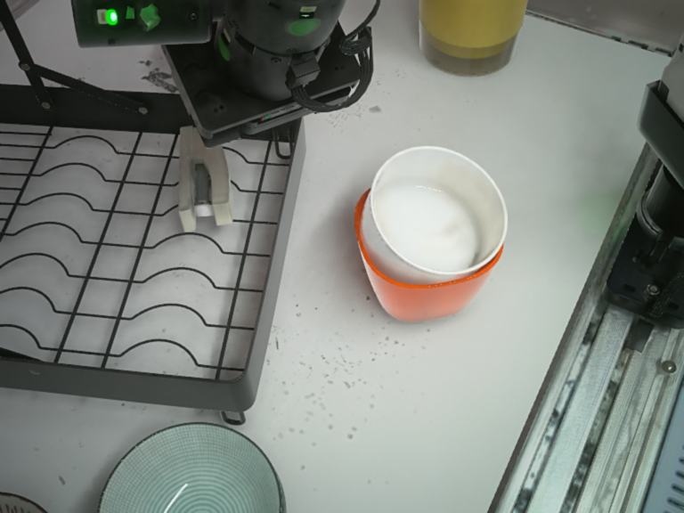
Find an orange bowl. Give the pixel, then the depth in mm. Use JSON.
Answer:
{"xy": [457, 294], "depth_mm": 565}

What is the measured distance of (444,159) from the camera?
1.910 feet

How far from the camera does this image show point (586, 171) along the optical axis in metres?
0.706

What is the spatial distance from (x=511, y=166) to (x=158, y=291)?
349 millimetres

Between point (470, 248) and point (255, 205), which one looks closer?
point (470, 248)

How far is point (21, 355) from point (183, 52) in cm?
25.5

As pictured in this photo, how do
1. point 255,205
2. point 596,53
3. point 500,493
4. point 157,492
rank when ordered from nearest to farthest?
point 157,492
point 500,493
point 255,205
point 596,53

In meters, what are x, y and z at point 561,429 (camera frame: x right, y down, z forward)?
(0.165, 0.130, 0.557)

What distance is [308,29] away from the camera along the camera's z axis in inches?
13.56

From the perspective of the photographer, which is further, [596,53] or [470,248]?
[596,53]

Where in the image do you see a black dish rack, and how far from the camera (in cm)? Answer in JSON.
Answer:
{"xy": [155, 117], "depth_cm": 70.3}

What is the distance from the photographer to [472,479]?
53.6 cm

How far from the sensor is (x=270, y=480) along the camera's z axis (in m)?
0.478

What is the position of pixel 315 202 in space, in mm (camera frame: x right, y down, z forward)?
(-25, -50, 692)

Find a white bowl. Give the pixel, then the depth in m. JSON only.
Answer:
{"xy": [443, 215], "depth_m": 0.603}

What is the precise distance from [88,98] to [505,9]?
16.00 inches

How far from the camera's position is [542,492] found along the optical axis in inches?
20.87

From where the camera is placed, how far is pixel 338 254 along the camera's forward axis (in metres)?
0.657

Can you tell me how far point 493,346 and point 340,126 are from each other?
282 millimetres

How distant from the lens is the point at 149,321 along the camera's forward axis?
621mm
